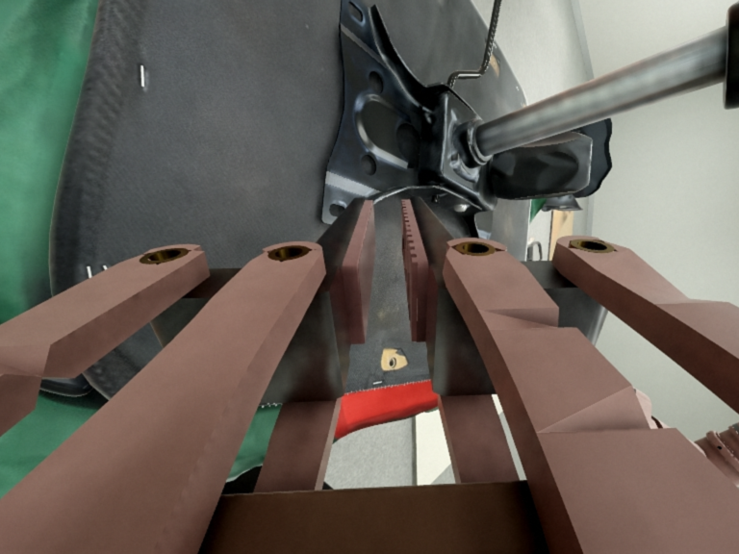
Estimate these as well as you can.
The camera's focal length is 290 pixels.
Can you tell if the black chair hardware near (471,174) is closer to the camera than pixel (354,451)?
yes

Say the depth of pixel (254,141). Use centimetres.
18.8 centimetres

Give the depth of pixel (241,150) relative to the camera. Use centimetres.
18.3 centimetres

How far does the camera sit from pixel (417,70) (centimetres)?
28.0 centimetres

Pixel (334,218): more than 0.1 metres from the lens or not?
yes

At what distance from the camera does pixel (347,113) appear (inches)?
8.7 inches

